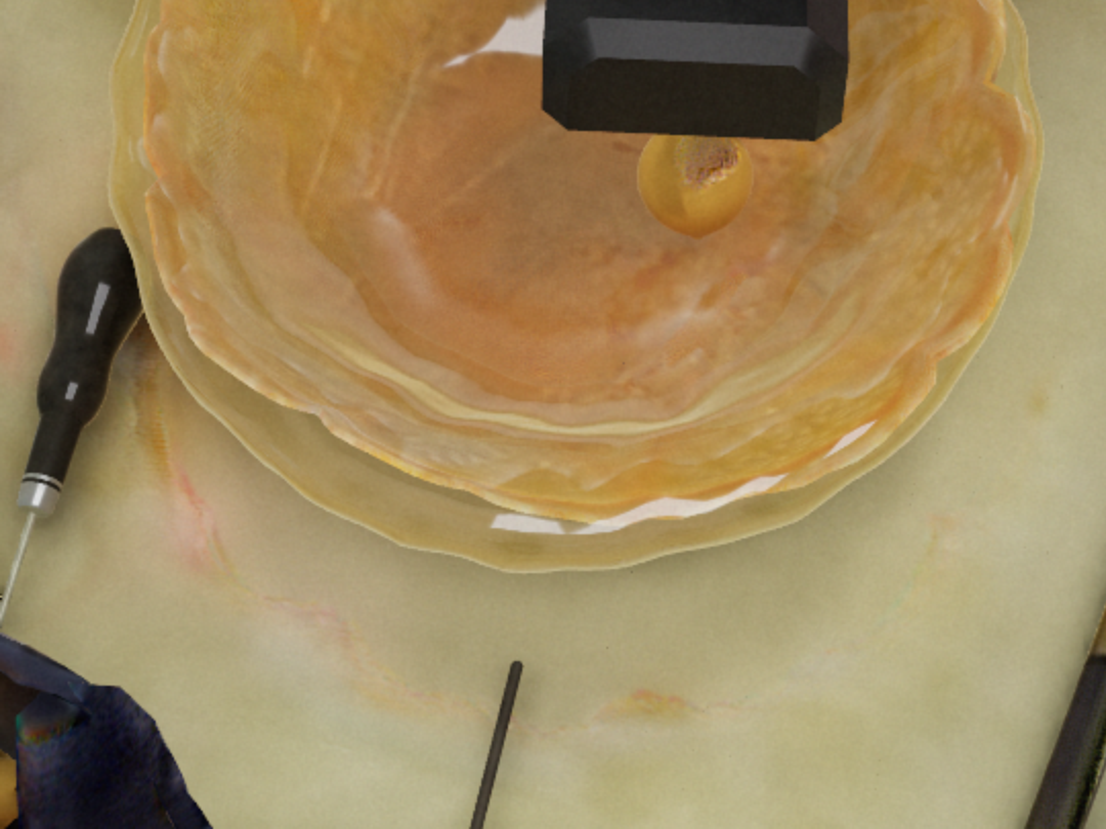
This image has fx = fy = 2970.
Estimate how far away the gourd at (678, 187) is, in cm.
70.3
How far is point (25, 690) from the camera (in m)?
0.635
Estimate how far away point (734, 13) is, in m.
0.591
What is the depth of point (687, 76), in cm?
59.3
